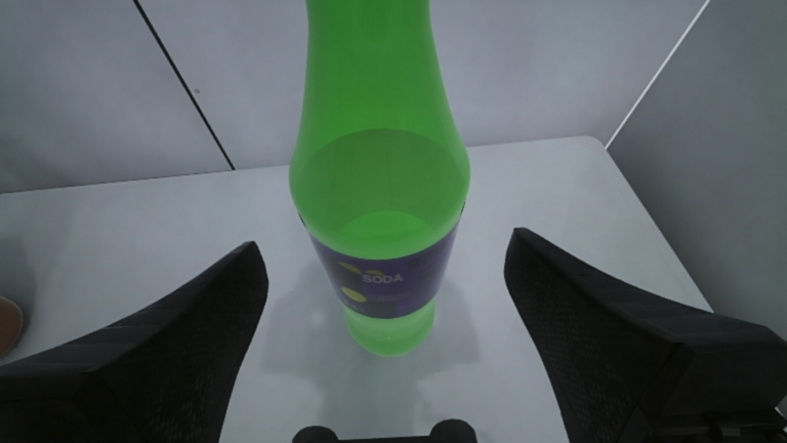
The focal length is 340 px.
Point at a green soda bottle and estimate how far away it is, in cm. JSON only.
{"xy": [359, 134], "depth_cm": 8.0}
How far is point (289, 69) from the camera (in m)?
0.260
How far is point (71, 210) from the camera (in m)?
0.314
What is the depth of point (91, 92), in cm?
25.8
